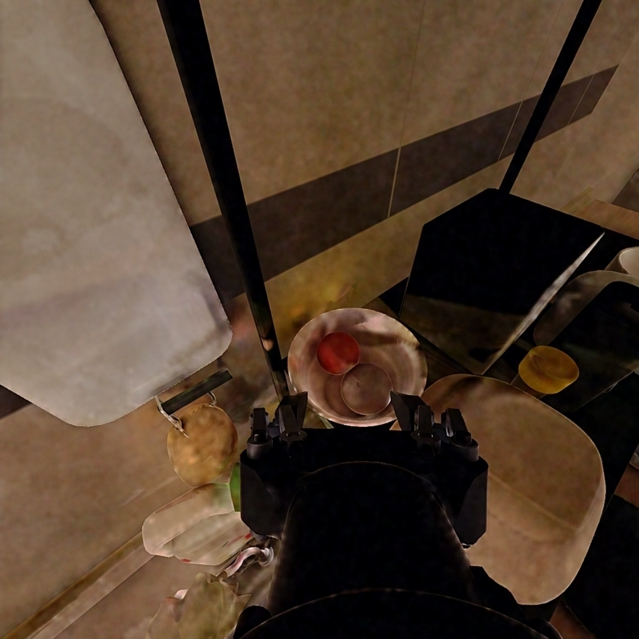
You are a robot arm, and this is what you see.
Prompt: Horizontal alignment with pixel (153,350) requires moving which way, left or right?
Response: left

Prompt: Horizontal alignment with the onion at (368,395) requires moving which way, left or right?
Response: right

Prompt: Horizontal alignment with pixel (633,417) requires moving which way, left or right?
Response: right

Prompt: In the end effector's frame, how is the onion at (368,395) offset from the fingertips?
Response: 0.022 m to the right, 0.021 m down, 0.064 m forward

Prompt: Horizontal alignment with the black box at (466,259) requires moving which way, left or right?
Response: right

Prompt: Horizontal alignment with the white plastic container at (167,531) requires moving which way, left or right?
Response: left

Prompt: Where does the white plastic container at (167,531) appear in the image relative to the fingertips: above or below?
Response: below

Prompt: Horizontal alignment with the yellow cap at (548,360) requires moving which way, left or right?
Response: right

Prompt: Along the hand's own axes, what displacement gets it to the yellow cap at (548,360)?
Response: 0.189 m to the right, 0.017 m up, 0.059 m forward

